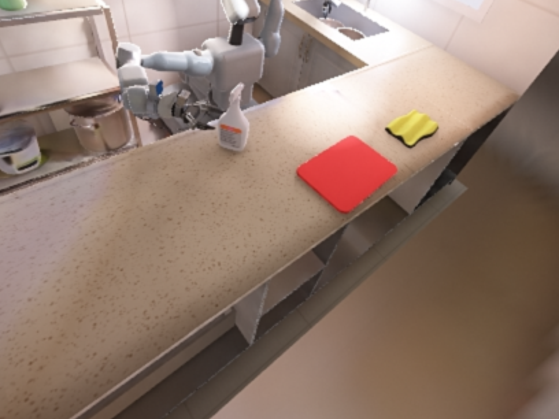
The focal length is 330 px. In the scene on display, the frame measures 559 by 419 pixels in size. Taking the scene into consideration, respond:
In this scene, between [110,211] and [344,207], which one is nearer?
[110,211]

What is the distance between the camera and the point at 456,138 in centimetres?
139.8

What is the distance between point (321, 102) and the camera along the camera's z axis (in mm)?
1421

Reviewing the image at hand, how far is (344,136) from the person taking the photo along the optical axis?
1.31 meters

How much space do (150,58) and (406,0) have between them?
1.64 m

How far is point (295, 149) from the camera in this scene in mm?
1222

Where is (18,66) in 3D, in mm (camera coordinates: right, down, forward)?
(-1329, -749, 1663)

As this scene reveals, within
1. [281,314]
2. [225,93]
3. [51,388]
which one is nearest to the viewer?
[51,388]

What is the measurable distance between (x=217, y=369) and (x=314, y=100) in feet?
3.88

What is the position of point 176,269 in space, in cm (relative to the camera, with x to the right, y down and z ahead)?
(-26.6, 14.4, 90.6)

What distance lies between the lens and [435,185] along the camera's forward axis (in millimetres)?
2194

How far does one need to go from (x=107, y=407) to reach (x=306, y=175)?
3.185ft

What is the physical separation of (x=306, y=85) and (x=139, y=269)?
5.708ft

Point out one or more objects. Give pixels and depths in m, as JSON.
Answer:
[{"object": "yellow cloth", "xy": [422, 123], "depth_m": 1.396}, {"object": "cooking pot", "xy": [99, 140], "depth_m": 1.898}, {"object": "white spray bottle", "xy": [230, 138], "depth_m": 1.130}, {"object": "white container", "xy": [14, 164], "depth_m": 1.750}, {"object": "red board", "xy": [348, 158], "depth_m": 1.211}]

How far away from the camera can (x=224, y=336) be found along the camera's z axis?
58.95 inches

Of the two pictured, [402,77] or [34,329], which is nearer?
[34,329]

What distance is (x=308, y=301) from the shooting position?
68.53 inches

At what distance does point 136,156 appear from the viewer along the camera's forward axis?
110.3 centimetres
